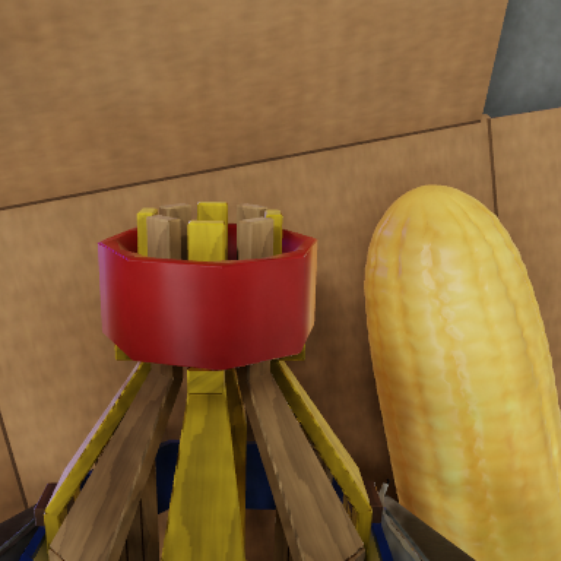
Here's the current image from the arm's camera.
sideways offset of the yellow corn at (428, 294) from fingertips: Right: 4.2 centimeters
up/down move to align with the yellow corn (tool frame): Up: 4.4 centimeters
fingertip approach offset of the yellow corn: 0.9 centimeters
